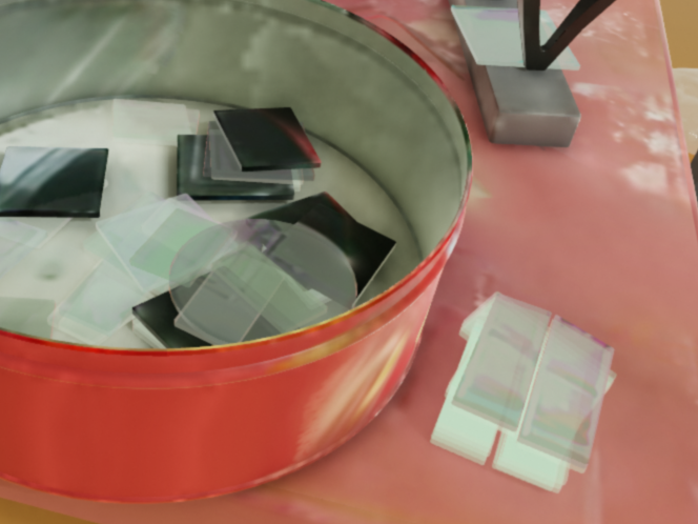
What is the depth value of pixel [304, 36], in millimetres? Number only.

452

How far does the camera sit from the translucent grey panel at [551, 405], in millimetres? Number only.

342

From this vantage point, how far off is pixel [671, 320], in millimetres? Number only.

436

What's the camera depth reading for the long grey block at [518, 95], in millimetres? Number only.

532

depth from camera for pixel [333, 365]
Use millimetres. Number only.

294

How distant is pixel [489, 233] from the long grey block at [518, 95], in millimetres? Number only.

111

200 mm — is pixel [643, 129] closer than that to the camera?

no

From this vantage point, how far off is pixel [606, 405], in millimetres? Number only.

388

